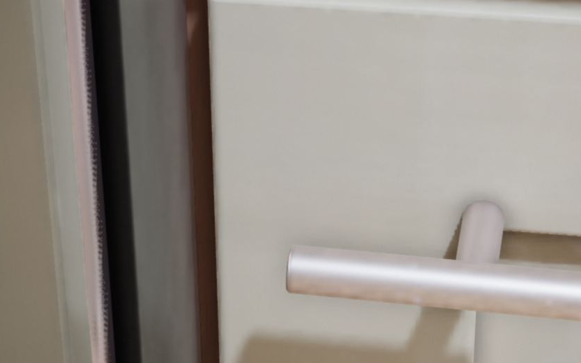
distance from camera to the spot at pixel (30, 132) (millimetres)? Just the number. -> 442
Is the spot at pixel (206, 338) at less than 1000 mm from the camera? Answer yes or no. -> yes
What is the distance between the camera and the spot at pixel (98, 127) (millimetres)? Just the number. -> 493
In this photo, does the spot at pixel (103, 221) lie less than 800 mm from the point the shot was taken from? Answer yes or no. -> yes
Could you check if the spot at pixel (451, 8) is closer to the camera than 900 mm? Answer yes or no. -> yes
Find the depth of the spot at pixel (516, 106). [millimetres] Just the number. -> 531
what is distance of the spot at pixel (327, 228) to the camera
[millimetres] Just the number. -> 559
how far is it the spot at pixel (516, 106) to the spot at pixel (30, 132)
[millimetres] Just the number. -> 128
